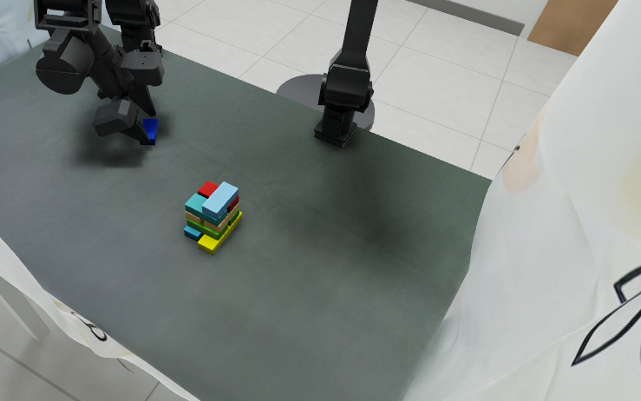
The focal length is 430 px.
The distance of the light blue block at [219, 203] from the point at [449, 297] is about 0.36 m.
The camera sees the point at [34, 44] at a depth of 0.90 m.
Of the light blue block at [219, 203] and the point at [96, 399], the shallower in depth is the light blue block at [219, 203].
